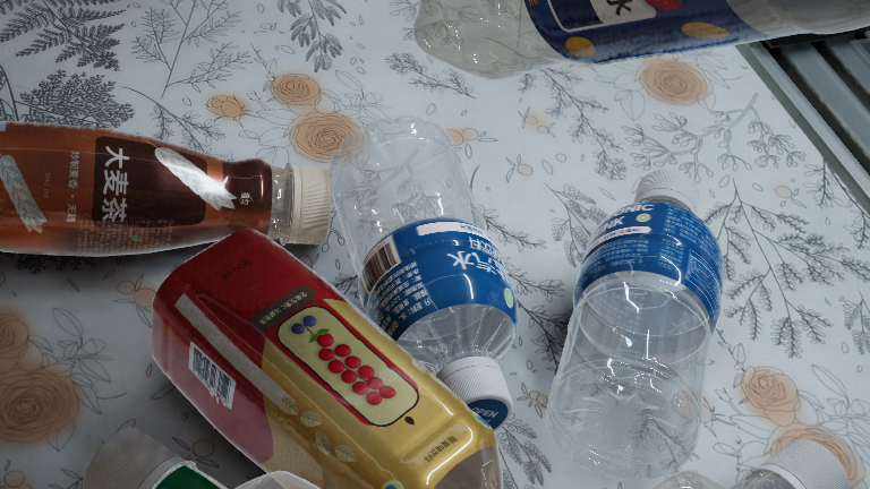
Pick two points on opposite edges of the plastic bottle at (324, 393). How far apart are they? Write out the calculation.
True size ≈ 7.4 cm
Endpoints: (259, 466), (382, 329)
Apparent size = √((382 - 259)² + (466 - 329)²) = 184 px
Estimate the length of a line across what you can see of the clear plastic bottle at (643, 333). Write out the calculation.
True size ≈ 6.1 cm
Endpoints: (569, 319), (711, 347)
Apparent size = √((711 - 569)² + (347 - 319)²) = 145 px
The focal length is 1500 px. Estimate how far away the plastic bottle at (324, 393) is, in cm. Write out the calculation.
Depth = focal length · true size / apparent size = 1500 · 7.4 / 184 = 60.3 cm
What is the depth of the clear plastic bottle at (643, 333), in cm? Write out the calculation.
Depth = focal length · true size / apparent size = 1500 · 6.1 / 145 = 63.1 cm
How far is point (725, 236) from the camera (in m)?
0.749
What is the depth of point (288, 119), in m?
0.776
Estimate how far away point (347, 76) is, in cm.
80.7
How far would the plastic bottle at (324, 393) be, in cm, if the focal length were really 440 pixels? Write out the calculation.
Depth = focal length · true size / apparent size = 440 · 7.4 / 184 = 17.7 cm
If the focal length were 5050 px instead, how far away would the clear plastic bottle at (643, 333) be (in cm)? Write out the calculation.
Depth = focal length · true size / apparent size = 5050 · 6.1 / 145 = 212.4 cm
